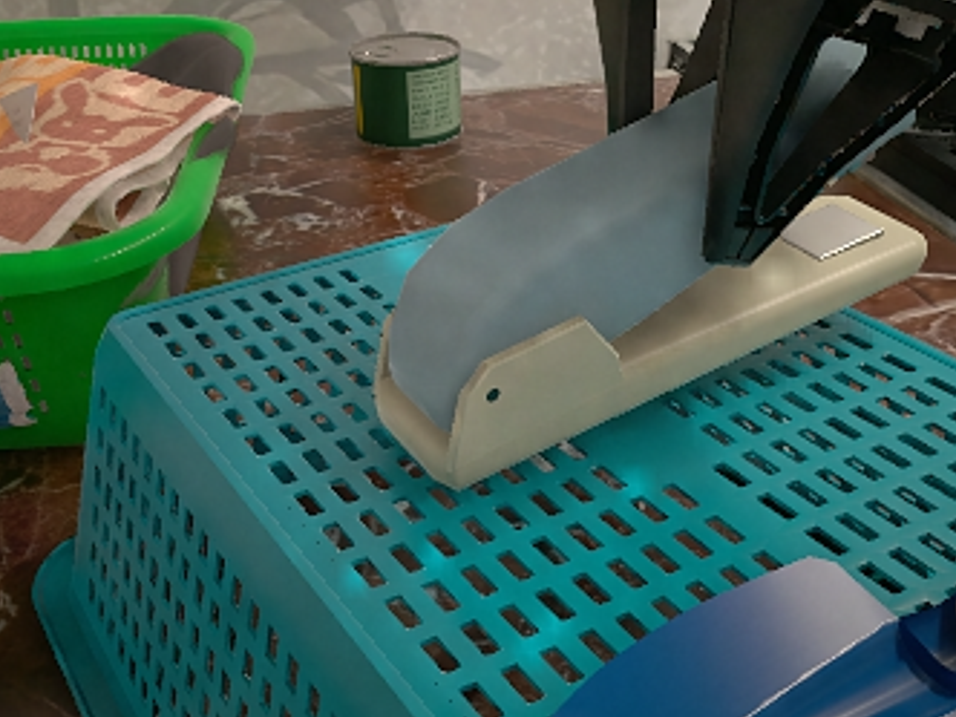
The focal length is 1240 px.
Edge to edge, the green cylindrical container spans 7.0 cm.
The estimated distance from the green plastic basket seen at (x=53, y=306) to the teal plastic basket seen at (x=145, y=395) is 13.8 cm.
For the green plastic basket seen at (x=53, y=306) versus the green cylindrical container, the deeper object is the green cylindrical container.
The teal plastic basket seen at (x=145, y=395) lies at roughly 34.4 cm from the camera.
